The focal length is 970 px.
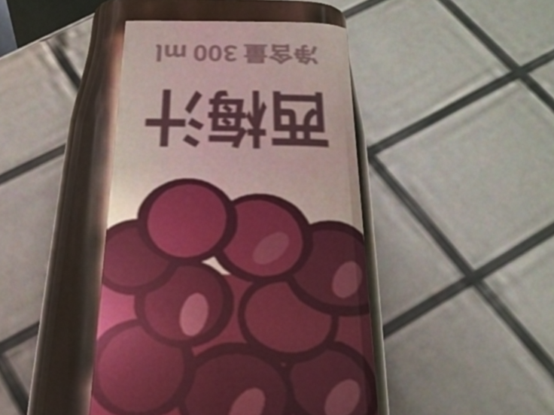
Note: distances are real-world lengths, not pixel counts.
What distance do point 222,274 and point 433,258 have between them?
80 mm

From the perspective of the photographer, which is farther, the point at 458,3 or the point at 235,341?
the point at 458,3

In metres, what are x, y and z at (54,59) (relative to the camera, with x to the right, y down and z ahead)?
(-0.055, -0.037, 0.237)

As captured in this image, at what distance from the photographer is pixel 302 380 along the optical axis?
0.138 metres

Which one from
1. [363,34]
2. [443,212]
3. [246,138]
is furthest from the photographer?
[363,34]

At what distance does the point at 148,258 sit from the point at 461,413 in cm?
8.1

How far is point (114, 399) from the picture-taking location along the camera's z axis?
0.134 m

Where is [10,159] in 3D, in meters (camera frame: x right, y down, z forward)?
(-0.062, -0.011, 0.220)

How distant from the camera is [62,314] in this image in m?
0.142

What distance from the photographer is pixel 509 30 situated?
25.1 cm

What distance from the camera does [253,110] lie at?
0.164m

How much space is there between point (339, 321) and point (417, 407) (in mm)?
59

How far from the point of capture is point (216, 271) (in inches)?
5.77

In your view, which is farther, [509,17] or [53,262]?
[509,17]

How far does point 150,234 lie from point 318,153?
0.031 m

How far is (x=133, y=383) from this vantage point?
13.6 centimetres

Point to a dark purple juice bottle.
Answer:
(248, 133)

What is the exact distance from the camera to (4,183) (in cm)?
21.6
